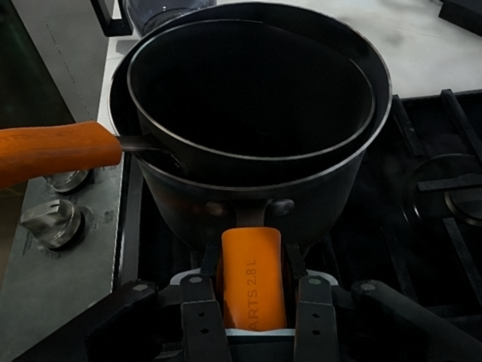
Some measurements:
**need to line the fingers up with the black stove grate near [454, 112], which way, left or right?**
right

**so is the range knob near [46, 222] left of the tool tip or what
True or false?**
true

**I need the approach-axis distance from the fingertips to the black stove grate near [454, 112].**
about 28.0 cm

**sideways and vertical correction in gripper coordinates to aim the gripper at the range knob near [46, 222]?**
left: 20.0 cm, down: 5.3 cm

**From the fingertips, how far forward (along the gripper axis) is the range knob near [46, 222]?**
about 20.8 cm

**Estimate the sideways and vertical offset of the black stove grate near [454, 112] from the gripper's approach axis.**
right: 23.2 cm, up: 5.0 cm

